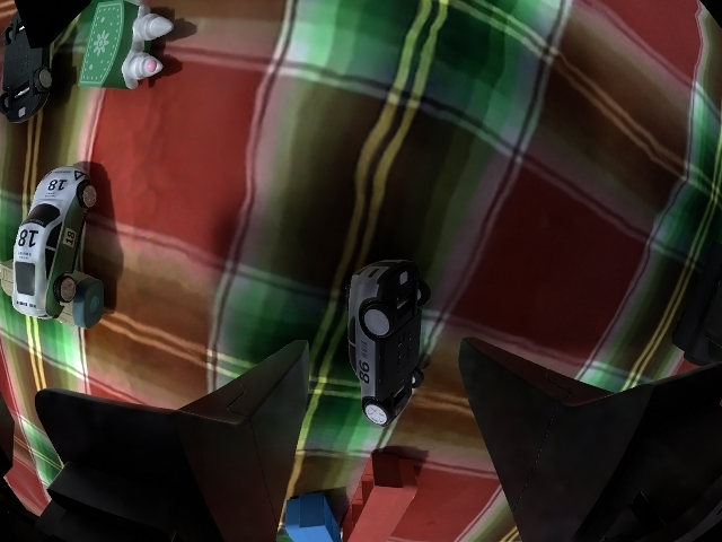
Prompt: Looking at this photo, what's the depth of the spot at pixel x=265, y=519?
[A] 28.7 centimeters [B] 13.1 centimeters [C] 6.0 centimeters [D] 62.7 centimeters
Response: C

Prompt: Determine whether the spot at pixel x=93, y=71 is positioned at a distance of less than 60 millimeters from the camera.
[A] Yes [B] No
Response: B

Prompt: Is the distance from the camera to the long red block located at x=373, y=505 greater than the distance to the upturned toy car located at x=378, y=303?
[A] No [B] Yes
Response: B

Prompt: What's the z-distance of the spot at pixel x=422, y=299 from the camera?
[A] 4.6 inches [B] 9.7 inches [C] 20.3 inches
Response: A

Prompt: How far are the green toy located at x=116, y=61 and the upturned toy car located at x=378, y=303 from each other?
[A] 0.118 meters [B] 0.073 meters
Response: A

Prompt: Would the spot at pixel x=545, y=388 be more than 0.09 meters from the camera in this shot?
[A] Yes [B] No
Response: B

